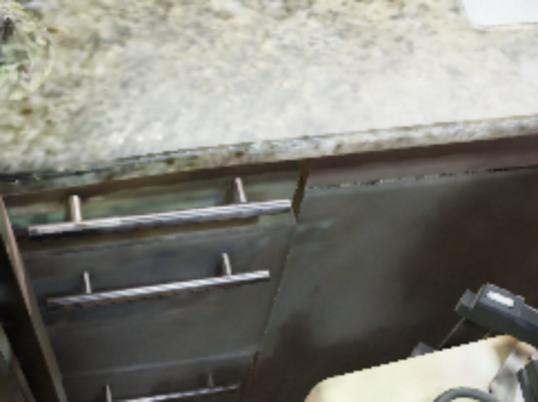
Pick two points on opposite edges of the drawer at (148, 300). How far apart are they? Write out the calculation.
Real size ≈ 24.2 cm
Edge pixels: (42, 317), (282, 279)
Size in pixels = √((282 - 42)² + (317 - 279)²) = 243 px
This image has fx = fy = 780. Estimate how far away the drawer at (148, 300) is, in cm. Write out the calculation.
Distance = focal length · real size / size in pixels = 780 · 24.2 / 243 = 77.7 cm
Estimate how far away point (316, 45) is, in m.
0.586
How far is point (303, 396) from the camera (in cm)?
117.1
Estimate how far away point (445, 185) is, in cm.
69.4
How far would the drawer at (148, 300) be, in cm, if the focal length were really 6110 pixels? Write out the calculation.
Distance = focal length · real size / size in pixels = 6110 · 24.2 / 243 = 608.5 cm
